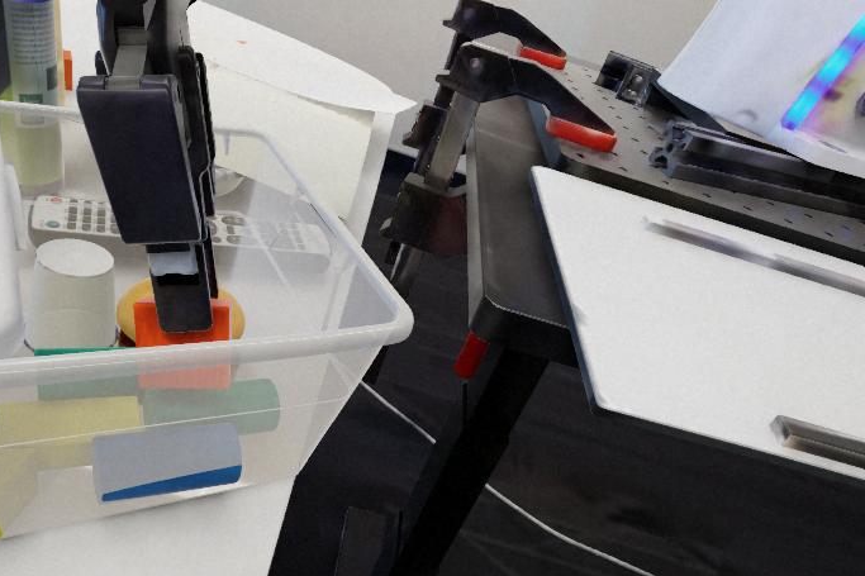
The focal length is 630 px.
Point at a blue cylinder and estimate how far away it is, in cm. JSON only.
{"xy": [152, 489], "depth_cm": 27.6}
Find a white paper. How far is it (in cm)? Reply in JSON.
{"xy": [302, 77], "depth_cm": 73.1}
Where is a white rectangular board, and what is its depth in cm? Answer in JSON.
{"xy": [716, 294], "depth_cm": 26.9}
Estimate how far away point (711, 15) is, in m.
0.42
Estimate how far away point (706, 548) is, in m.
1.48
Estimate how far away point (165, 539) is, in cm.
28.1
